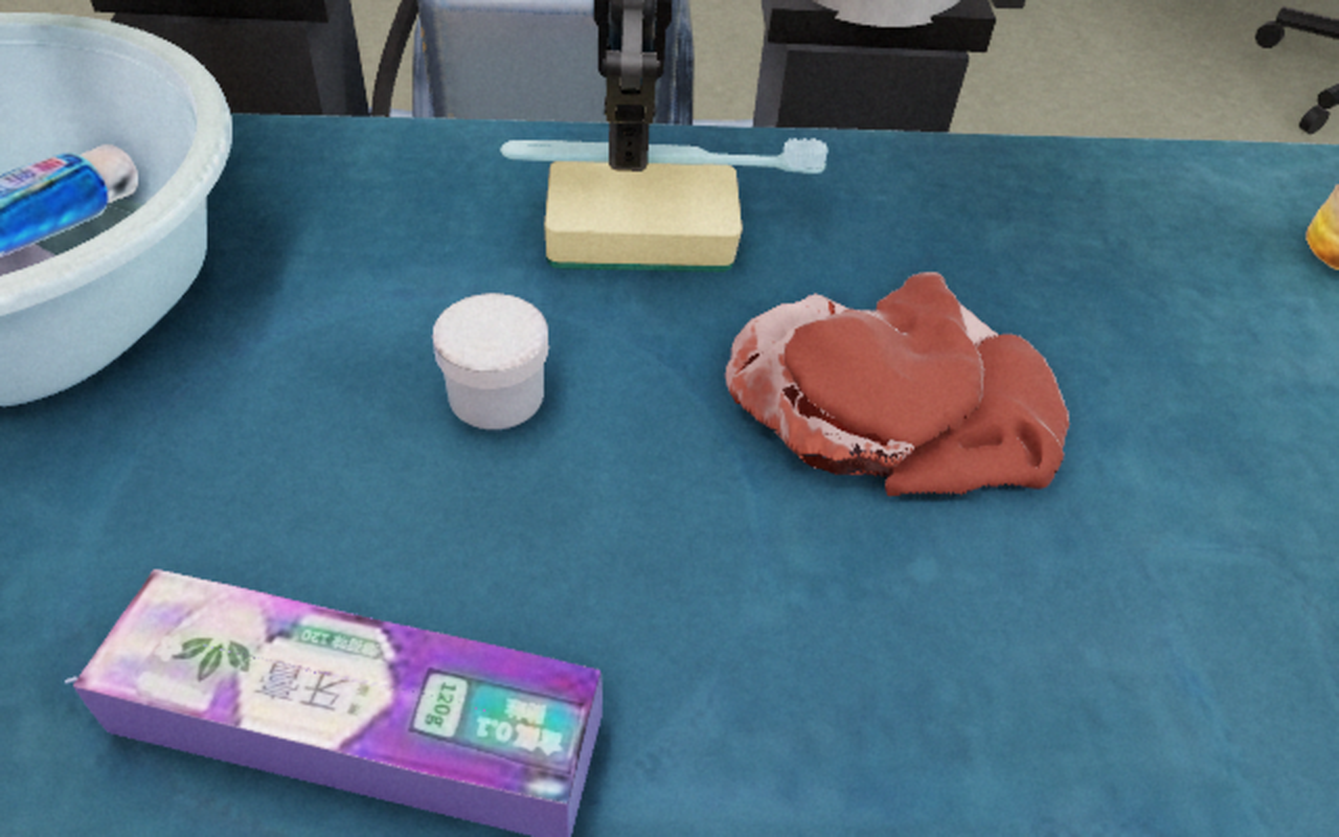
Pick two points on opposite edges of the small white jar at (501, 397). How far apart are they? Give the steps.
Actual size ≈ 4.6 cm
Edges: (450, 402), (543, 394)
Apparent size = √((543 − 450)² + (402 − 394)²) = 93 px
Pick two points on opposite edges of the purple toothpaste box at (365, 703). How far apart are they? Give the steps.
Actual size ≈ 18.8 cm
Edges: (105, 641), (589, 758)
Apparent size = √((589 − 105)² + (758 − 641)²) = 498 px
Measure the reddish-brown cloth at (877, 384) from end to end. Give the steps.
Actual size ≈ 17.6 cm
Edges: (728, 389), (1056, 379)
Apparent size = √((1056 − 728)² + (389 − 379)²) = 328 px
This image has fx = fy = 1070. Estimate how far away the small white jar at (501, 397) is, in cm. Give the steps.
Depth = focal length × actual size ÷ apparent size = 1070 × 4.6 ÷ 93 = 52.9 cm
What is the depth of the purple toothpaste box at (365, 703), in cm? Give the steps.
Depth = focal length × actual size ÷ apparent size = 1070 × 18.8 ÷ 498 = 40.4 cm
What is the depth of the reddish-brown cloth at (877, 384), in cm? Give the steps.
Depth = focal length × actual size ÷ apparent size = 1070 × 17.6 ÷ 328 = 57.4 cm
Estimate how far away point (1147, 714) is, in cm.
45.3
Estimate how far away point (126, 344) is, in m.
0.549
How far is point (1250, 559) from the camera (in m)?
0.511
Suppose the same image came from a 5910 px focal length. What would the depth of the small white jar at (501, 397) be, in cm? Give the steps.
Depth = focal length × actual size ÷ apparent size = 5910 × 4.6 ÷ 93 = 292.3 cm
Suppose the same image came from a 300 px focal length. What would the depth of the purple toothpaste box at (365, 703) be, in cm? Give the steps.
Depth = focal length × actual size ÷ apparent size = 300 × 18.8 ÷ 498 = 11.3 cm
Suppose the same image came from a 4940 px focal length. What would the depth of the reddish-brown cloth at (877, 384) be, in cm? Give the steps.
Depth = focal length × actual size ÷ apparent size = 4940 × 17.6 ÷ 328 = 265.1 cm
